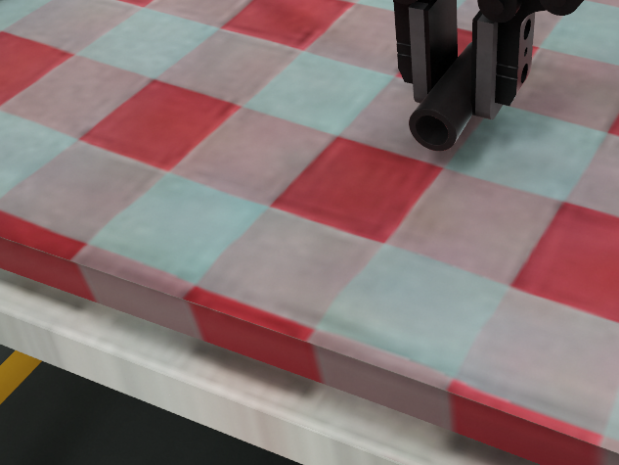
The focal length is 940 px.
sensor-to-black marker cap located at x=428, y=118 distance - 0.299 m
lens-to-surface at x=410, y=324 distance - 0.257 m
3D dist the surface at x=410, y=324 to the black marker cap located at x=428, y=118 - 0.075 m
range the surface at x=115, y=250 to the surface at x=195, y=336 - 0.035 m
the surface at x=286, y=267 depth from viewpoint - 0.279 m
dist the surface at x=564, y=136 to the surface at x=307, y=144 - 0.087 m
the surface at x=286, y=267 distance from the surface at x=209, y=289 - 0.023 m
the surface at x=115, y=250 camera range - 0.292 m
